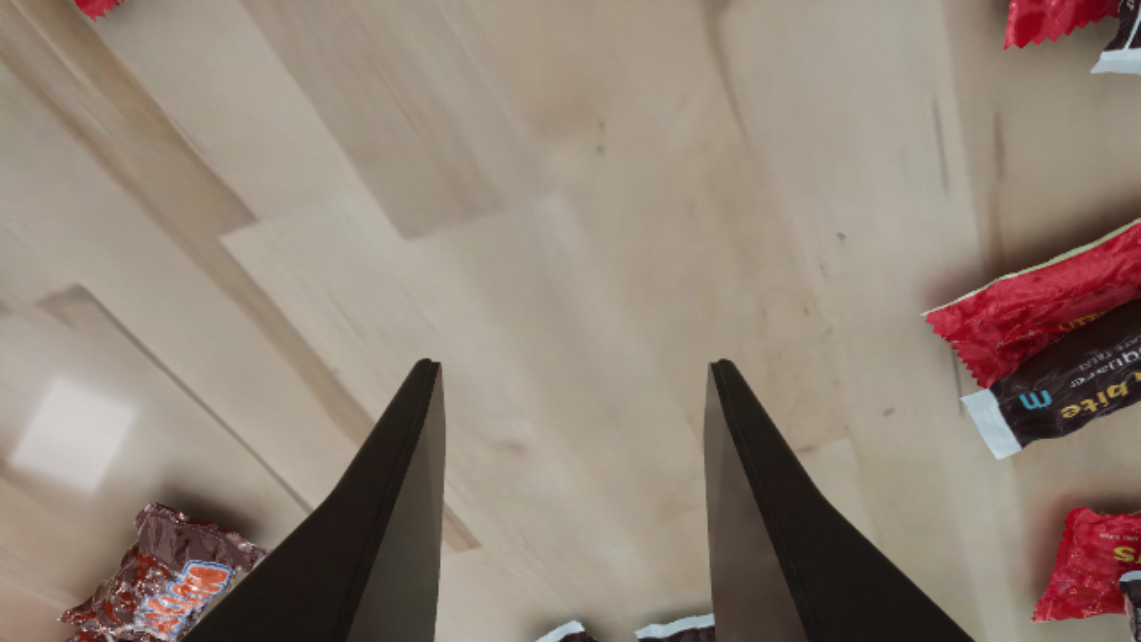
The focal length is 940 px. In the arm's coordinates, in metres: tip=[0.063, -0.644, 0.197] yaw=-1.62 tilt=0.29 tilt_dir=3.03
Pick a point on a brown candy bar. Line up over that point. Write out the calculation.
Brown candy bar: pixel (168, 573)
Spot straight below the gripper: (582, 6)
Offset right in the image: about -0.141 m
Offset up in the image: about -0.196 m
Image right, in the arm's axes = (cos(yaw), sin(yaw)) = (cos(-1.62), sin(-1.62)) = (-0.049, -0.999)
Image up, in the arm's axes = (-sin(yaw), cos(yaw)) = (0.999, -0.049)
Move = offset right * image right + offset up * image up = -0.141 * (-0.049, -0.999) + (-0.196) * (0.999, -0.049) = (-0.189, 0.150) m
Goal = tip + move = (0.063, -0.644) + (-0.189, 0.150) = (-0.126, -0.494) m
Distance to move = sqrt((-0.189)^2 + 0.150^2) = 0.241 m
Lined up before the move (within 0.02 m)? 0.241 >= 0.02, so no
